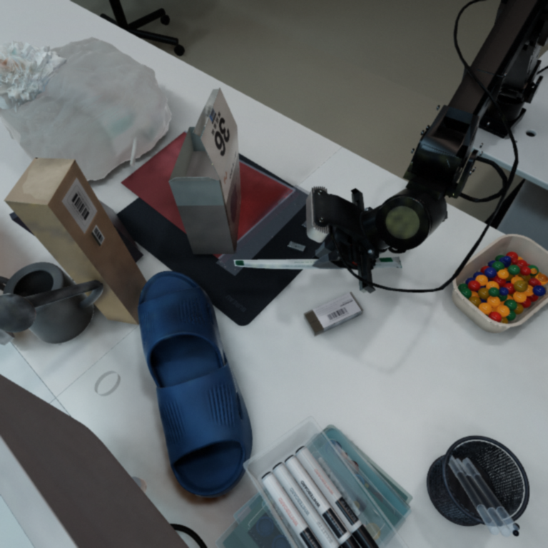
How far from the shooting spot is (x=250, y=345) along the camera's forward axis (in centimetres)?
69.2

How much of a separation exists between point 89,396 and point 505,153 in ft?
2.945

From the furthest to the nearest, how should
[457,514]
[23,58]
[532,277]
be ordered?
[23,58], [532,277], [457,514]

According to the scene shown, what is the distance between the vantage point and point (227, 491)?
0.566m

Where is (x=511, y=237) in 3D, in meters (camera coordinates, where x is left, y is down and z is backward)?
(-0.392, -0.059, -0.714)

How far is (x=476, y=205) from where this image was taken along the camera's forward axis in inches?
69.34

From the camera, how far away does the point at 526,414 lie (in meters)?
0.609

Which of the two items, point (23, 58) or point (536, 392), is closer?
point (536, 392)

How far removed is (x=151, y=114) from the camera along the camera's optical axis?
0.876 meters

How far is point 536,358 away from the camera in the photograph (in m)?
0.651

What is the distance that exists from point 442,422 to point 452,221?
36.8 cm

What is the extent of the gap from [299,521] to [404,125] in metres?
1.923

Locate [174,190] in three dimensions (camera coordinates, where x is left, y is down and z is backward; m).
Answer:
(0.150, -0.125, -0.655)

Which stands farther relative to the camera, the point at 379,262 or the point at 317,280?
the point at 317,280

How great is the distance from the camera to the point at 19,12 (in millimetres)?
1324

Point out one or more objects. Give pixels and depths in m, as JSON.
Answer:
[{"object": "clear plastic case", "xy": [320, 447], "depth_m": 0.542}, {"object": "brown cardboard box", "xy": [71, 203], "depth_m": 0.515}, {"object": "wrapped straw", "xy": [295, 264], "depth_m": 0.667}]

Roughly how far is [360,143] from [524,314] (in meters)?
1.479

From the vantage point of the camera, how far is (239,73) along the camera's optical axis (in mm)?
2348
